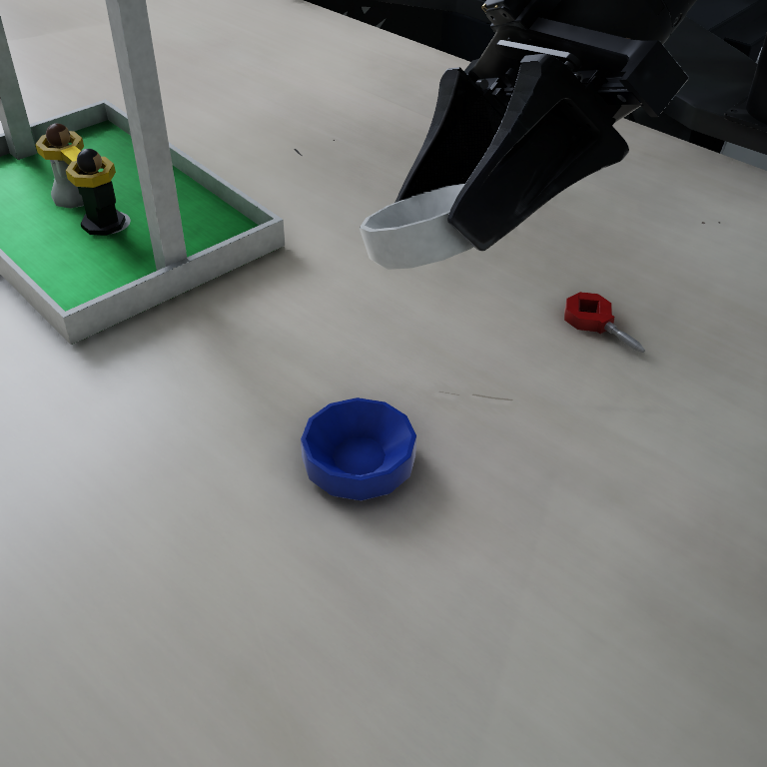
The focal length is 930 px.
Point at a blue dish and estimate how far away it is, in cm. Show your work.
Pixel: (382, 445)
Edge pixels: (300, 440), (415, 457)
Size in pixels = sqrt((415 - 300)**2 + (457 - 440)**2) = 116 px
Actual size ~ 6.0 cm
Depth = focal length * actual size / size in pixels = 930 * 6.0 / 116 = 48.1 cm
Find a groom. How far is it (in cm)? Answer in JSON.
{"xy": [95, 221], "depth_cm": 63.8}
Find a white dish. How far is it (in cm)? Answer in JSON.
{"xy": [407, 236], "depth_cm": 39.2}
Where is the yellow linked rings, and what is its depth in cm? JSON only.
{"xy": [68, 154], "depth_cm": 63.0}
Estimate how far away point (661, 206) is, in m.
0.687
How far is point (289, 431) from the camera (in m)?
0.511
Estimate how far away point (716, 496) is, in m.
0.480
